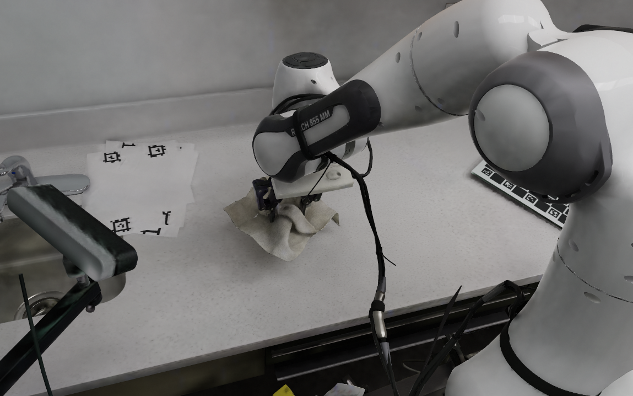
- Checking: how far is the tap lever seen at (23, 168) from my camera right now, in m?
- It's about 1.046 m away.
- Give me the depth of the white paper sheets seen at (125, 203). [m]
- Approximately 1.120 m.
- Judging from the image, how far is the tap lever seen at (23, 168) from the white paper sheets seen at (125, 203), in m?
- That's roughly 0.207 m.
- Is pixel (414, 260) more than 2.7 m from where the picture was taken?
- no
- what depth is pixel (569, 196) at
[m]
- 0.408 m.
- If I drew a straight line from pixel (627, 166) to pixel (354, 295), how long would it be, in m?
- Approximately 0.667 m.
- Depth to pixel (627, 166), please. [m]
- 0.391 m, roughly.
